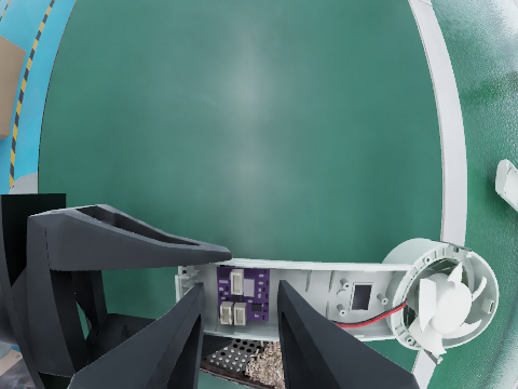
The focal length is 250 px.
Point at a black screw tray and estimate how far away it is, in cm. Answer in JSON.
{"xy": [204, 366], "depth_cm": 17.5}
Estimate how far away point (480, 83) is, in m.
0.185
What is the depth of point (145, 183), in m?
0.179
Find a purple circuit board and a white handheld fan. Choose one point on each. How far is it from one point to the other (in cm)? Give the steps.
Purple circuit board: at (253, 305), depth ≈ 11.7 cm
White handheld fan: at (507, 183), depth ≈ 17.8 cm
Difference across the image ≈ 30.3 cm
Depth difference = 17.8 − 11.7 = 6.1 cm
Straight-line distance = √(difference across the image² + depth difference²) = √(30.3² + 6.1²) = 30.9 cm
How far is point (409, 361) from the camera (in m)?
0.214
